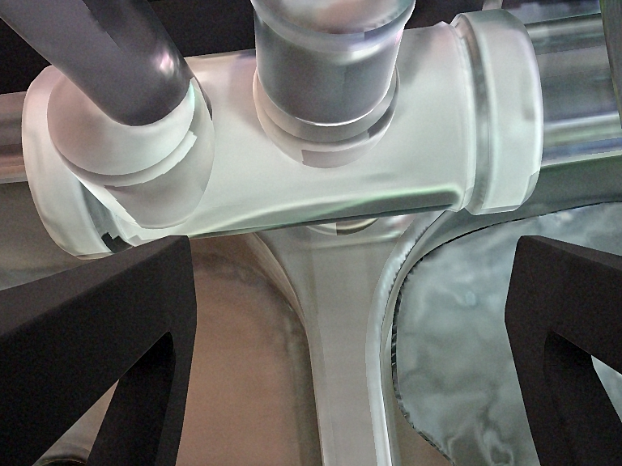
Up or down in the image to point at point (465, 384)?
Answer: down
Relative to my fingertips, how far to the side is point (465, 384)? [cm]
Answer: 6.5 centimetres to the right
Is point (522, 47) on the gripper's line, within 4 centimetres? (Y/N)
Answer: N
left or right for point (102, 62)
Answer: left
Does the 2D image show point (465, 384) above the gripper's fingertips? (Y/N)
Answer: N
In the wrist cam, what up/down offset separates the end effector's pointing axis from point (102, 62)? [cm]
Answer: 1.7 centimetres up
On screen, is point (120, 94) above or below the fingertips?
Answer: above
